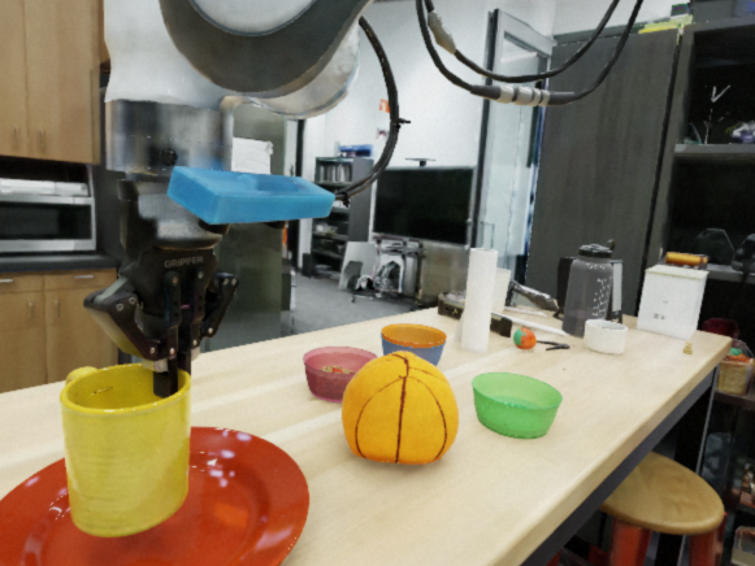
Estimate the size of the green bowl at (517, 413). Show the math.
Physical span ~ 10.6 cm
Edge pixels: (473, 395), (555, 416)
Span in the image = sqrt((555 - 473)**2 + (416 - 395)**2) = 85 px
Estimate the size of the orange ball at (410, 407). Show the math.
Physical span ~ 13.3 cm
Edge pixels: (342, 402), (458, 412)
Span in the image = sqrt((458 - 342)**2 + (412 - 402)**2) = 116 px
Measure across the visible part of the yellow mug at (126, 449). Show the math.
Physical span ~ 12.5 cm
Edge pixels: (126, 364), (126, 535)
Span in the image = 535 - 364 = 171 px
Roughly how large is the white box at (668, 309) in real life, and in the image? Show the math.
Physical span ~ 18.6 cm
Edge pixels: (663, 336), (677, 267)
Span in the image = sqrt((677 - 663)**2 + (336 - 267)**2) = 70 px
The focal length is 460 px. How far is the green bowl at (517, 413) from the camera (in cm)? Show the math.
Distance from the camera = focal length * physical span / span in the image = 460 * 10.6 / 85 = 57.4 cm
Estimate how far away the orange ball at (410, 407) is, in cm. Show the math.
Distance from the camera = focal length * physical span / span in the image = 460 * 13.3 / 116 = 52.7 cm
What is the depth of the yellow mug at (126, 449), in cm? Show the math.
Distance from the camera = focal length * physical span / span in the image = 460 * 12.5 / 171 = 33.6 cm
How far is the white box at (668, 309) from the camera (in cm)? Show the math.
Distance from the camera = focal length * physical span / span in the image = 460 * 18.6 / 70 = 122.2 cm
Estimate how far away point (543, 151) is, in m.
1.709
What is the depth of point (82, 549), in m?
0.372
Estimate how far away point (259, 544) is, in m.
0.372
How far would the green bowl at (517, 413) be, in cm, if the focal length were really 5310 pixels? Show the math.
Distance from the camera = focal length * physical span / span in the image = 5310 * 10.6 / 85 = 662.2 cm
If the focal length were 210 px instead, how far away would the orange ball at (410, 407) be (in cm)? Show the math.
Distance from the camera = focal length * physical span / span in the image = 210 * 13.3 / 116 = 24.1 cm
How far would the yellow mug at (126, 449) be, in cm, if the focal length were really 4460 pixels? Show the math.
Distance from the camera = focal length * physical span / span in the image = 4460 * 12.5 / 171 = 326.0 cm
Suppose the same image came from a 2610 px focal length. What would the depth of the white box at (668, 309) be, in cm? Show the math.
Distance from the camera = focal length * physical span / span in the image = 2610 * 18.6 / 70 = 693.5 cm
